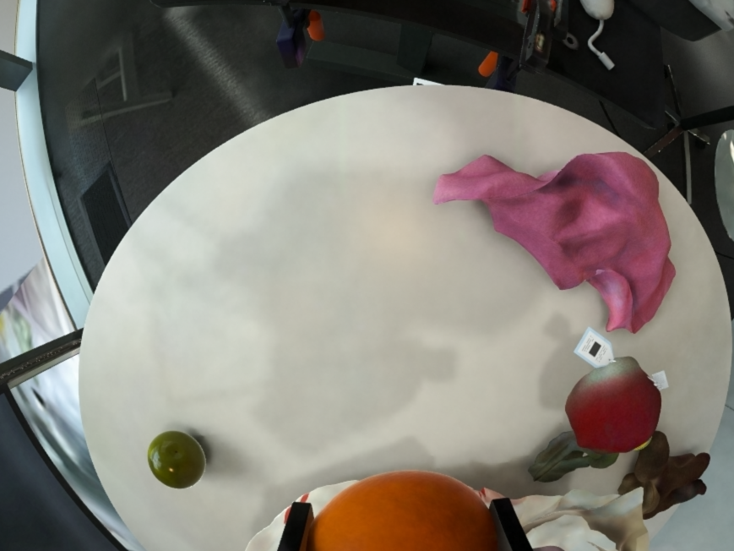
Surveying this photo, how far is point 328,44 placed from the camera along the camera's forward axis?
905mm

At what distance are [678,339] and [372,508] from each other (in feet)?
1.351

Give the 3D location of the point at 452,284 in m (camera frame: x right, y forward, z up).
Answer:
(0.070, 0.271, -0.007)

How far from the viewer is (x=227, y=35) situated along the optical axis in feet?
3.047

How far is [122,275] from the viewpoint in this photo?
0.279m

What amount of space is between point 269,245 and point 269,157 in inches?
2.87

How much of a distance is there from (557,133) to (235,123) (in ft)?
3.360

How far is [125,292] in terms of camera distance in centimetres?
28.1

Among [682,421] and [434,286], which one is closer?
[434,286]

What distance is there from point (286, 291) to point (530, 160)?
0.769ft

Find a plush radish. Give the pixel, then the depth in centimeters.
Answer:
(620, 402), 18.3 centimeters

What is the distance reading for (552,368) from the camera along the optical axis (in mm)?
281

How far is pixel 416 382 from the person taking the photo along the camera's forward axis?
285mm

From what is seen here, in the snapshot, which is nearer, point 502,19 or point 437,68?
point 502,19

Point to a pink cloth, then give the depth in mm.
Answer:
(602,235), 202 mm

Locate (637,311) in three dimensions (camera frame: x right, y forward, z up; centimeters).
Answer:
(25.9, 25.0, -3.6)

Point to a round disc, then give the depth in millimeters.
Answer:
(726, 188), 924 millimeters

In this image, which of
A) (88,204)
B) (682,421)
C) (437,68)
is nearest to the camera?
(682,421)

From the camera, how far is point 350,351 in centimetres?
28.2

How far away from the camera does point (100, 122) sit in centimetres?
98.0
